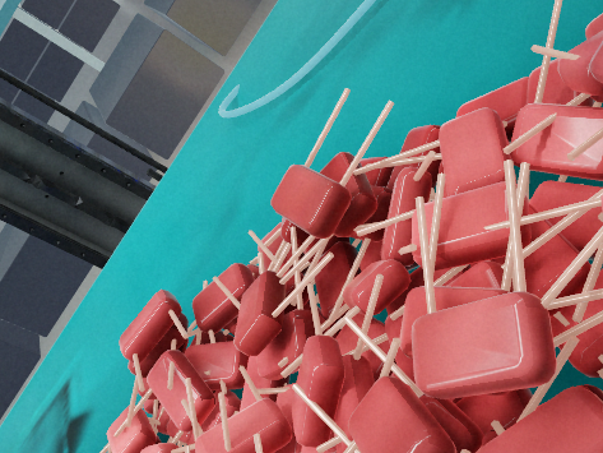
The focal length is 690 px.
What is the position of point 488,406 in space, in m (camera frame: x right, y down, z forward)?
(0.025, 0.024, 0.094)

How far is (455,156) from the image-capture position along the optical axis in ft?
0.358

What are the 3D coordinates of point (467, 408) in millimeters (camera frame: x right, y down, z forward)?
(23, 25, 96)

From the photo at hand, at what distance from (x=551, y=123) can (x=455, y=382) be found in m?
0.045

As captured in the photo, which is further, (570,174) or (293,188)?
(293,188)

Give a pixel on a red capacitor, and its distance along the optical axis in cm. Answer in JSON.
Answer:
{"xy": [386, 416], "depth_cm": 8.7}

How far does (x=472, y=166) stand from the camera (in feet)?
0.349

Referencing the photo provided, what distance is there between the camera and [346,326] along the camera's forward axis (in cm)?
12.4

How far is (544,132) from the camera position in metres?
0.104

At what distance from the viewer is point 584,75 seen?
0.305 ft

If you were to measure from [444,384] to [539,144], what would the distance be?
0.043 m

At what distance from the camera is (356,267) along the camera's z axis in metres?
0.123

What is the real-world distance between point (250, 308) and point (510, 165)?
0.057m

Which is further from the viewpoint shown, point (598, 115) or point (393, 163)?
point (393, 163)

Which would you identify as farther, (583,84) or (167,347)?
(167,347)

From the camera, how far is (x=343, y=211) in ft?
0.386

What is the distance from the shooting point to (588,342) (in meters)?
0.088

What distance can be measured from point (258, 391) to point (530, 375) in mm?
70
